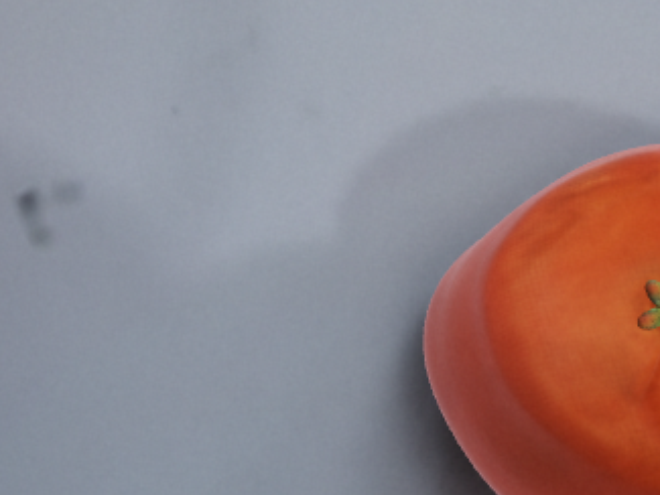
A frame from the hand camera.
- range offset the spot at [419, 380] behind the orange mandarin @ [624, 406] (mm): 52
- Euclidean the orange mandarin @ [624, 406]–the spot at [135, 250] (mm): 92
- depth to the spot at [634, 240] (mm): 229
- the spot at [206, 491] camera range (mm): 274
- estimated depth of the spot at [135, 250] (mm): 281
